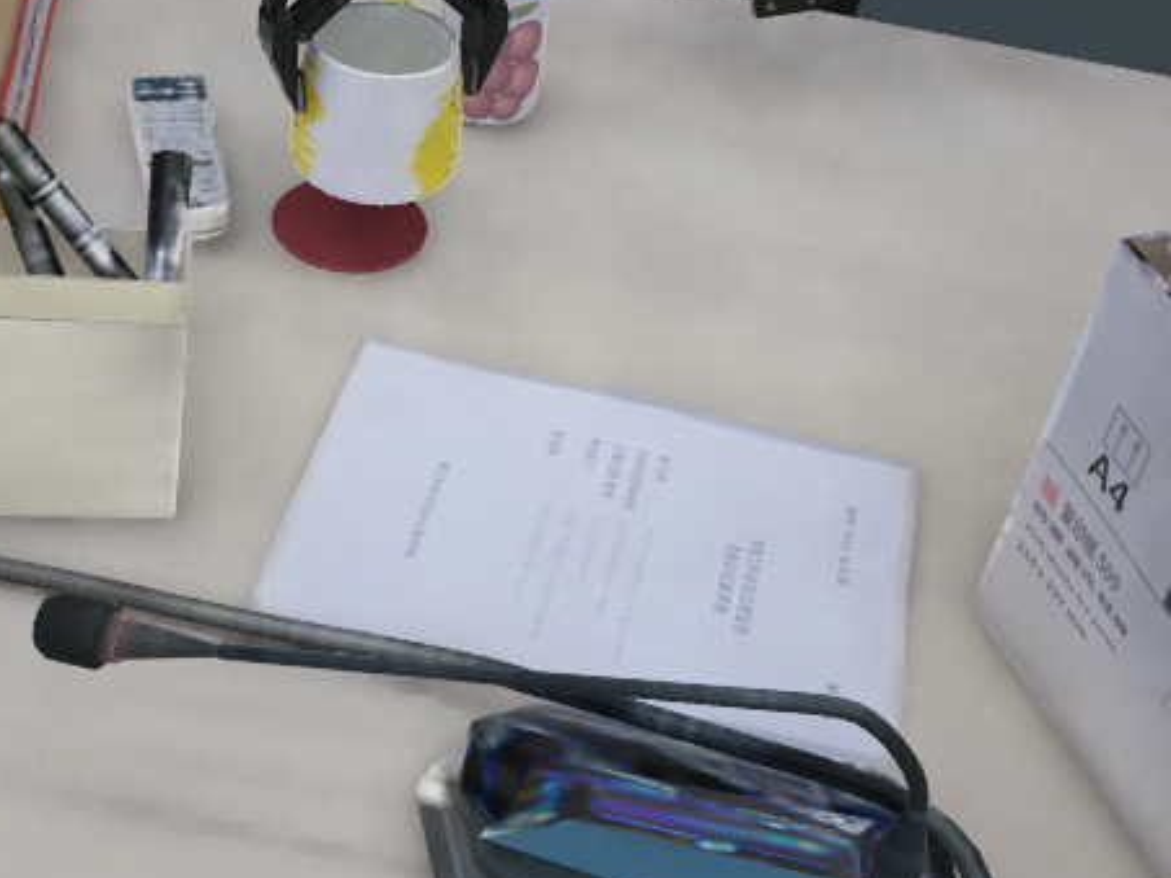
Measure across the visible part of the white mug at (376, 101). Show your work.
Actual size ≈ 11.5 cm
Edges: (376, 0), (376, 203)
Size in pixels = 203 − 0 = 203 px
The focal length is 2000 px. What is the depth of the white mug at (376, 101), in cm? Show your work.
Distance from the camera = focal length × actual size / size in pixels = 2000 × 11.5 / 203 = 113.3 cm
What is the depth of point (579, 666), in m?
0.921
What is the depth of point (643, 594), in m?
0.963
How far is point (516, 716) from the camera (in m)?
0.878
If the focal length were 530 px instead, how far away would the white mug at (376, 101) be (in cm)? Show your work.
Distance from the camera = focal length × actual size / size in pixels = 530 × 11.5 / 203 = 30.0 cm
